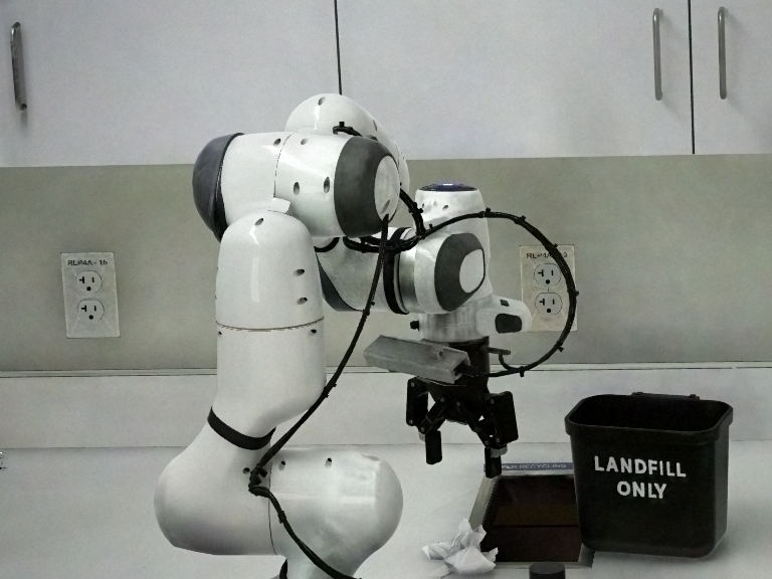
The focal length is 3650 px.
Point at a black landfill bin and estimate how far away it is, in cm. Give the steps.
Pixel: (669, 452)
Opposite edges: (640, 554), (650, 393)
Span in the image = √((650 − 640)² + (554 − 393)²) = 161 px
Actual span ≈ 19.9 cm
Depth = focal length × actual span / span in the image = 3650 × 19.9 / 161 = 451.1 cm
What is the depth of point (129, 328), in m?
4.801
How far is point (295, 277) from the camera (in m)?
3.674
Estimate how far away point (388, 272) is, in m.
4.099
